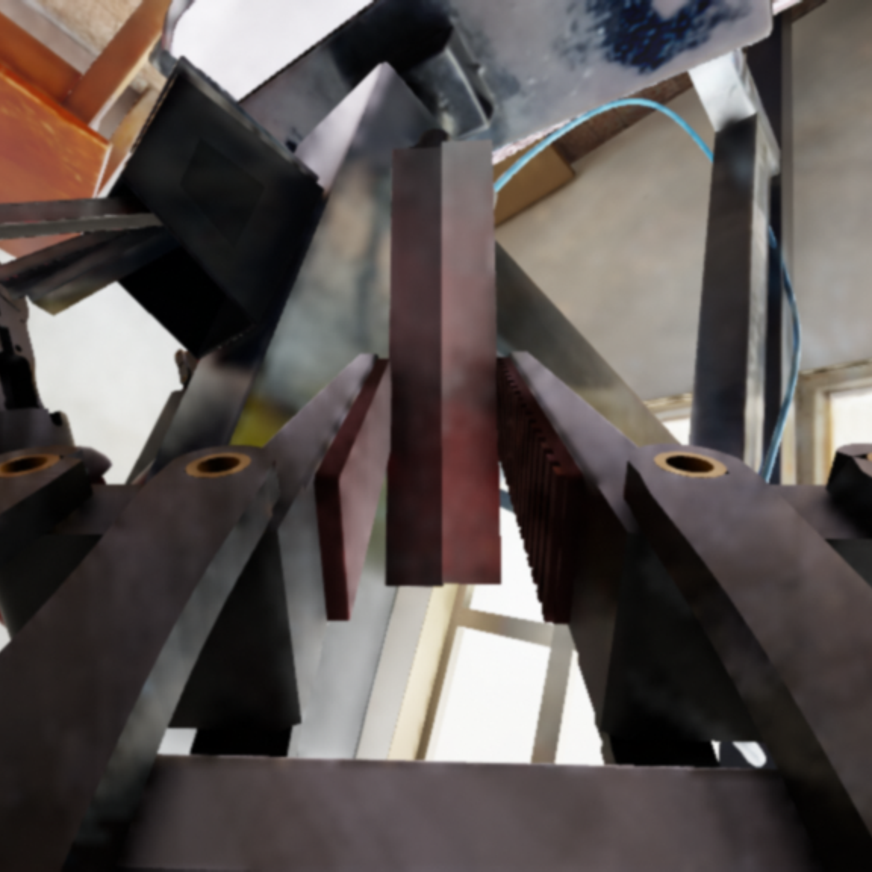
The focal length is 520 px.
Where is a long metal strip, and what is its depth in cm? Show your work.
Position in the image: (407, 255)
Edge pixels: (414, 148), (414, 587)
Apparent span = 587 - 148 = 439 px
True span ~ 11.3 cm
Depth = focal length * true span / apparent span = 520 * 11.3 / 439 = 13.4 cm
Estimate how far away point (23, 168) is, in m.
1.20
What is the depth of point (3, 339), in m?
0.39
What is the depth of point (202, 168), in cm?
18.7
